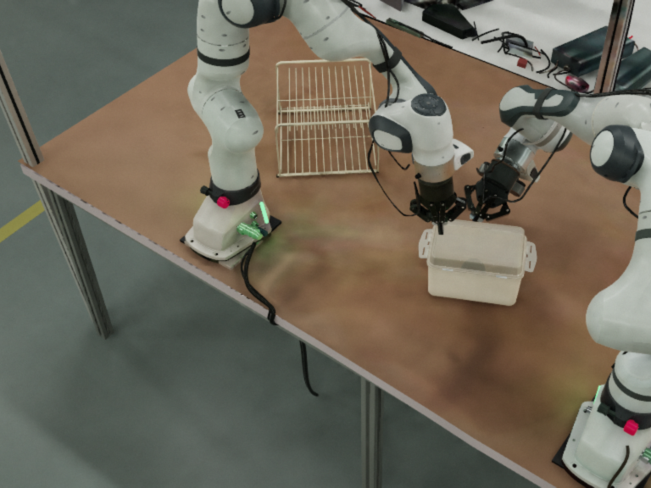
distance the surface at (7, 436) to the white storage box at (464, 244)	5.1 feet.
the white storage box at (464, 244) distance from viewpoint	6.5 feet.
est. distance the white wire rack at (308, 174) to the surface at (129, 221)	1.6 feet.
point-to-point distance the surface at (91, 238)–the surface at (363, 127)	4.2 feet.
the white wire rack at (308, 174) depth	7.7 feet.
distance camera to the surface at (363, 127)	8.1 feet.
